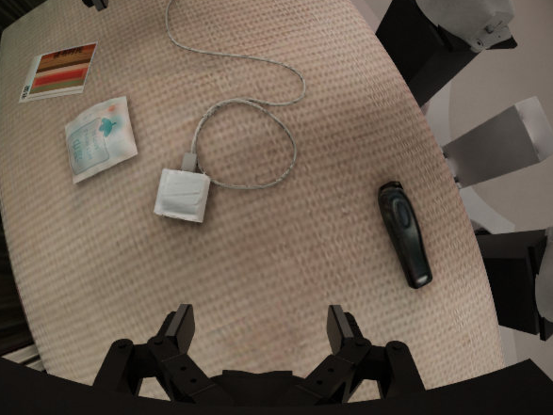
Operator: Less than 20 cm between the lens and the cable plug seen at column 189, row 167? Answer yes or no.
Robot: No
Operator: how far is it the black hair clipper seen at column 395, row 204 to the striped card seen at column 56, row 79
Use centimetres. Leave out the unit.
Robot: 50.4
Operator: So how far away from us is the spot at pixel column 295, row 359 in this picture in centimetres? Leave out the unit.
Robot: 31.2
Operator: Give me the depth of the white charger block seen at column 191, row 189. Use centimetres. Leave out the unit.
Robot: 30.5
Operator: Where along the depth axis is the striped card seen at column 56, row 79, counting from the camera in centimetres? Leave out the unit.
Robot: 34.2
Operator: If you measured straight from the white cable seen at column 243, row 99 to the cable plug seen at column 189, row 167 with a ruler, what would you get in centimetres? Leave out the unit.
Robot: 10.8
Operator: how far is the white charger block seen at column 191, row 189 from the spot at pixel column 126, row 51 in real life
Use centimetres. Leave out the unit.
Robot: 24.6
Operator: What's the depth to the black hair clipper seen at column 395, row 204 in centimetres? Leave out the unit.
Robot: 31.4
